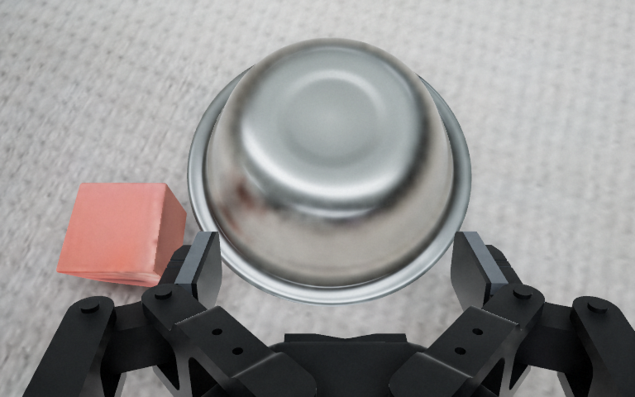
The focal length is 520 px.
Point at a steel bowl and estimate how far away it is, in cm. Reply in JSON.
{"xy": [339, 206], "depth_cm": 19.4}
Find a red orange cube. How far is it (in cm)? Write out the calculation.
Position in the image: (128, 223)
Endpoints: (68, 223), (183, 238)
Span in the image = sqrt((183 - 68)**2 + (238 - 223)**2) = 116 px
Actual span ~ 4.6 cm
Depth = focal length * actual span / span in the image = 520 * 4.6 / 116 = 20.6 cm
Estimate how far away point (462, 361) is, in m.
0.11
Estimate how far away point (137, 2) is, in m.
0.28
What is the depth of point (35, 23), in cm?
27.8
